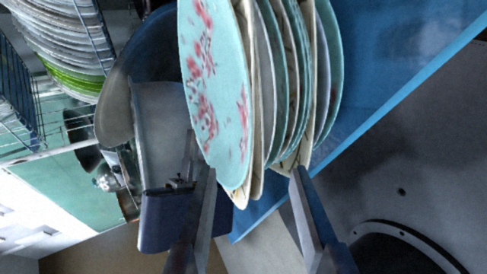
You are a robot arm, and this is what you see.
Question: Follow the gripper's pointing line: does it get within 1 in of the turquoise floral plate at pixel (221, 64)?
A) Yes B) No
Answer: B

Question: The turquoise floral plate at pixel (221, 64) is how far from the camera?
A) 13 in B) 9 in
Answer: B

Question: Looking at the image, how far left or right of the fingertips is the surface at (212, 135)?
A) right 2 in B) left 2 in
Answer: B

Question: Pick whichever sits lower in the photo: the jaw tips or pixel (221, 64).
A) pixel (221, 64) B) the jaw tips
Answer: B

